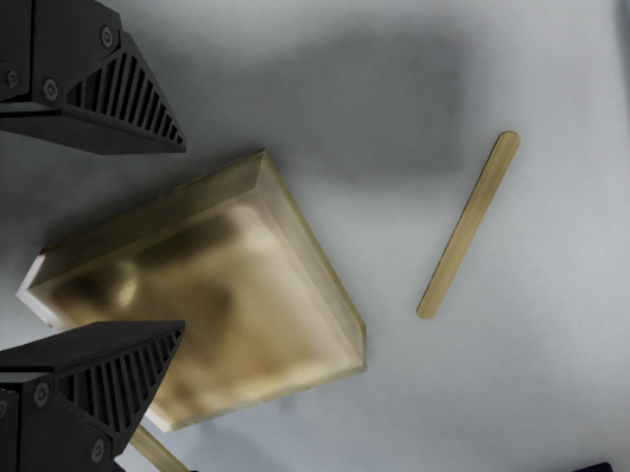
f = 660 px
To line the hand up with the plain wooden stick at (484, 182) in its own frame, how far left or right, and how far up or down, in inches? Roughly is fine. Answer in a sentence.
The in-plane displacement from the gripper axis to the plain wooden stick at (484, 182) amounts to 4 in right and 1 in up.

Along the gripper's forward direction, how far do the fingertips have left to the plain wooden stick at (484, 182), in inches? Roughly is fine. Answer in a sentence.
The remaining forward travel before the fingers are even with the plain wooden stick at (484, 182) is 4 in.

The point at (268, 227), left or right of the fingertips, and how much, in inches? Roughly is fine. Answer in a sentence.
Compared with the fingertips, the point at (268, 227) sits off to the side by 1 in right.

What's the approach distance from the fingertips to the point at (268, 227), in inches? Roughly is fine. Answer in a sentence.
Only counting the approach direction, the point at (268, 227) is forward of the fingertip plane by 2 in.

